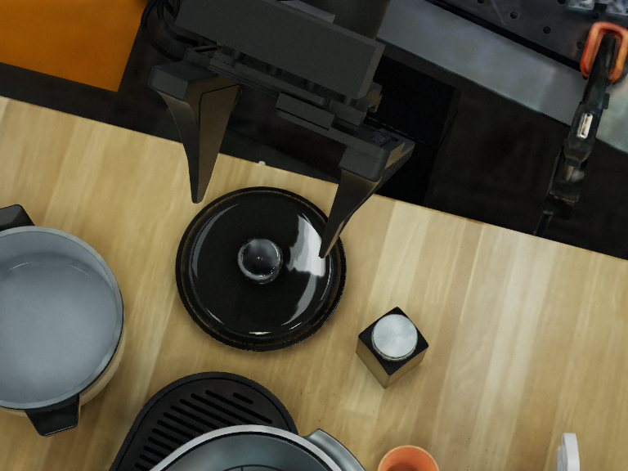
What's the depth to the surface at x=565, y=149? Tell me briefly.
99.8 centimeters, roughly.

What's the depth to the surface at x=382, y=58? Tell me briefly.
126.5 centimeters, roughly.

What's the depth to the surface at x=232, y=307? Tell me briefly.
104.8 centimeters, roughly.

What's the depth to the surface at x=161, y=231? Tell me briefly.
108.1 centimeters, roughly.

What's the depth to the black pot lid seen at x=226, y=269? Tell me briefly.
105.5 centimeters, roughly.

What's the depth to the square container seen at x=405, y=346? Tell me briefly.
99.1 centimeters, roughly.

